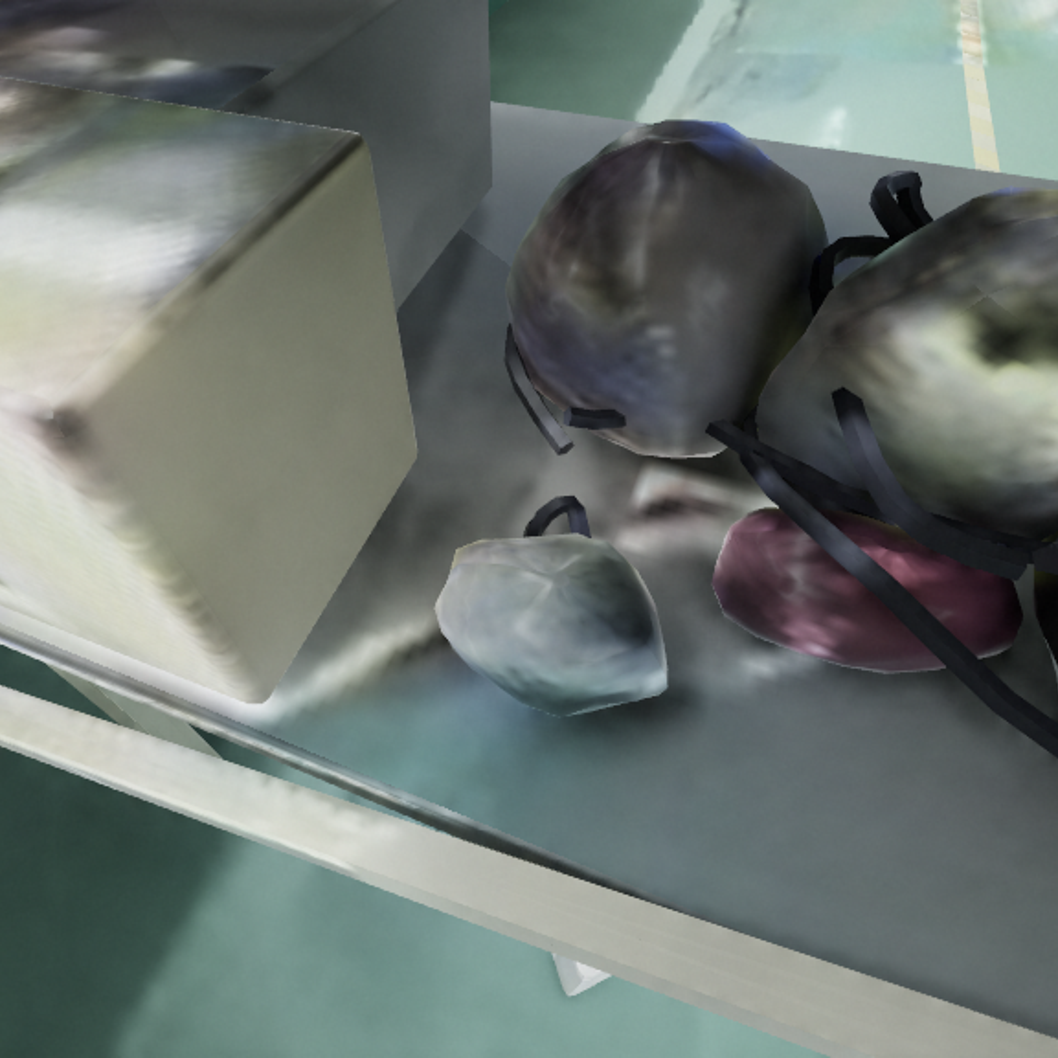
- the bag near [557, 599] est. width (millimetres): 59
